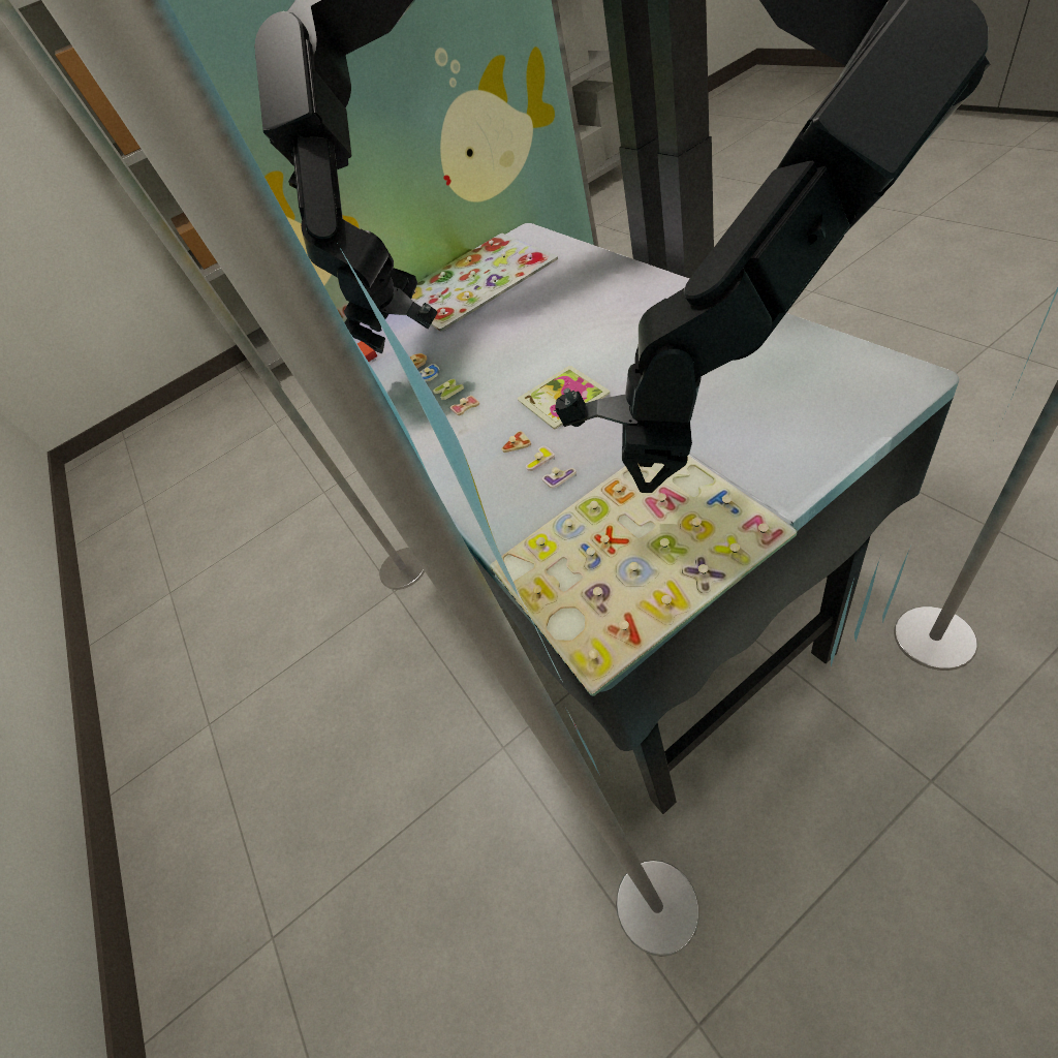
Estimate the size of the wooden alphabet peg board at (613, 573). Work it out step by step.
Real size ≈ 28.9 cm
Opposite edges: (540, 631), (729, 483)
Apparent size = sqrt((729 - 540)^2 + (631 - 483)^2) = 240 px
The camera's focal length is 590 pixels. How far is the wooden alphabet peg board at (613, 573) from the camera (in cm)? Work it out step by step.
Distance from the camera = focal length * real size / apparent size = 590 * 28.9 / 240 = 71.0 cm
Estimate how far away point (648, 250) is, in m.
1.12
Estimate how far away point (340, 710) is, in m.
1.53
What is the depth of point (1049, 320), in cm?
175.2
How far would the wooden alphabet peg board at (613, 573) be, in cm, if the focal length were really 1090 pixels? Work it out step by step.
Distance from the camera = focal length * real size / apparent size = 1090 * 28.9 / 240 = 131.3 cm
